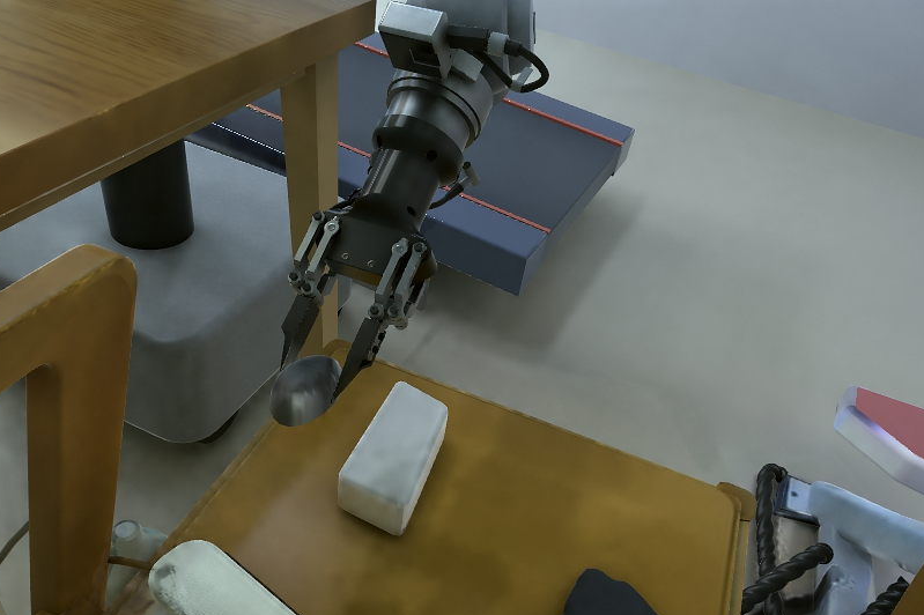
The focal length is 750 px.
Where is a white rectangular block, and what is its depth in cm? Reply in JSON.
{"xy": [394, 438], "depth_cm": 66.0}
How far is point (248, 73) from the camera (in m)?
0.593
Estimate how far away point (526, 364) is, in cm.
149.9
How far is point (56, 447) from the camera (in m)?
0.477
